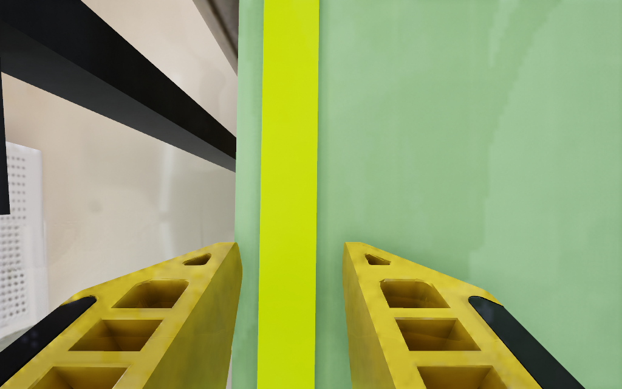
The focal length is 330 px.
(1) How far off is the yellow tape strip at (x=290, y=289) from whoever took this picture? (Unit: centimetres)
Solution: ~10.7 centimeters
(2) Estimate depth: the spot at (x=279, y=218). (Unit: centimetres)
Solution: ~10.8 centimeters
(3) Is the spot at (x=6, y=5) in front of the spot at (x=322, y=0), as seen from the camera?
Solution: no
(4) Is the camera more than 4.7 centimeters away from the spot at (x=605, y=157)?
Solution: yes
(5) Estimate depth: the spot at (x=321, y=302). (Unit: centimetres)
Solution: ~10.8 centimeters
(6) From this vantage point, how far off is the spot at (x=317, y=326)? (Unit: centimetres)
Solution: ~10.8 centimeters
